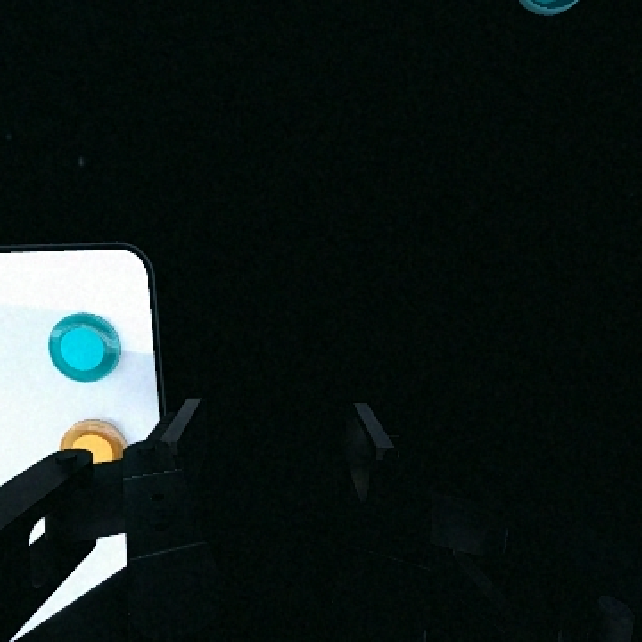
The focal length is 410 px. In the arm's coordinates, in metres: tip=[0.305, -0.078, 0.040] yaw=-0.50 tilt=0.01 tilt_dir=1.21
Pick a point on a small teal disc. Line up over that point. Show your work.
Small teal disc: pixel (74, 336)
Going straight down, the gripper lands at: (277, 397)
Error right in the image ≈ -0.085 m
Error up in the image ≈ 0.029 m
Image right, in the arm's axes = (cos(yaw), sin(yaw)) = (cos(-0.50), sin(-0.50)) = (0.878, -0.479)
Image up, in the arm's axes = (-sin(yaw), cos(yaw)) = (0.479, 0.878)
Move = error right × image right + error up × image up = -0.085 × (0.878, -0.479) + 0.029 × (0.479, 0.878) = (-0.061, 0.066) m
Target = tip + move = (0.305, -0.078) + (-0.061, 0.066) = (0.244, -0.012) m
Distance to move = √((-0.061)² + 0.066²) = 0.090 m
Already lined up (within 0.02 m)? 0.090 ≥ 0.02, so no
